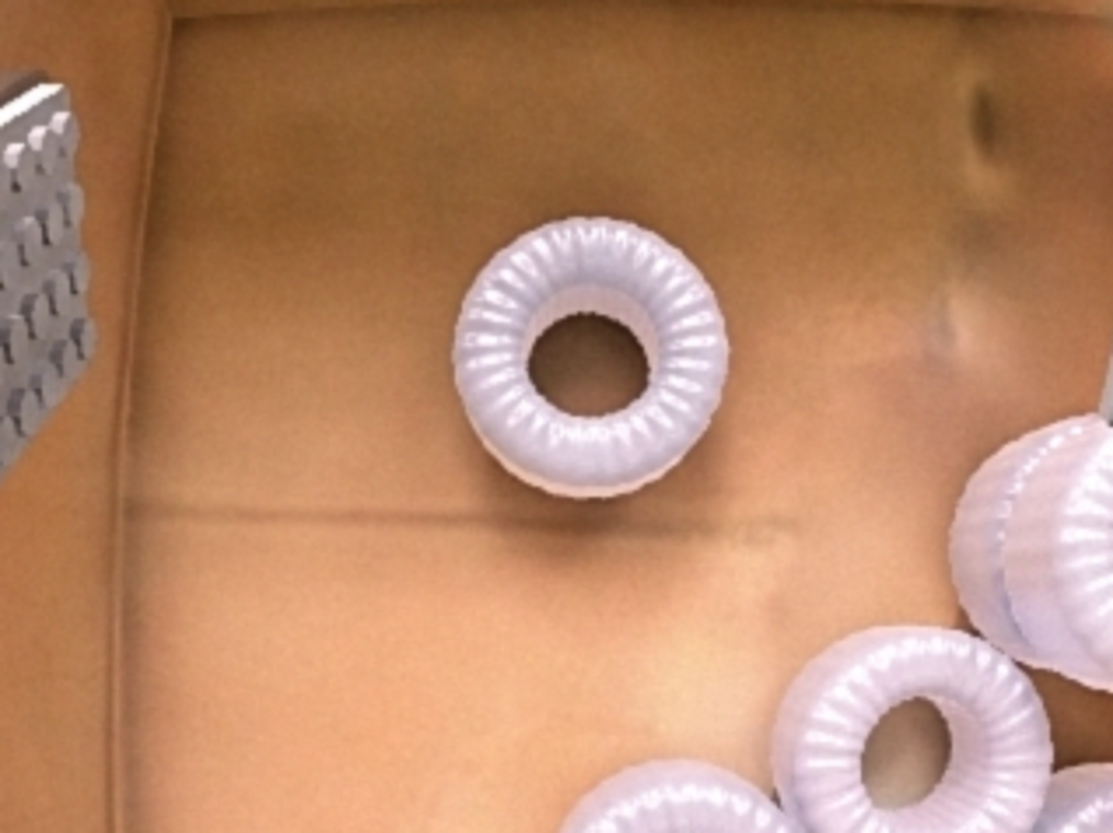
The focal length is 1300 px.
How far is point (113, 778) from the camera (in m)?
0.309
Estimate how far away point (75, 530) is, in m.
0.288
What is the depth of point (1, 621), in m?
0.240
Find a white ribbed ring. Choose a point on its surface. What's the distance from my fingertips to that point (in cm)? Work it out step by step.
Where the fingertips would meet: at (613, 203), depth: about 10.0 cm
White ribbed ring: at (631, 449), depth: about 29.6 cm
Forward = object depth - fingertip depth = 29.6 - 10.0 = 19.6 cm
Right of the fingertips: about 0.2 cm
Down from the fingertips: about 2.8 cm
Distance = sqrt(forward^2 + right^2 + down^2) = sqrt(19.6^2 + 0.2^2 + 2.8^2) = 19.8 cm
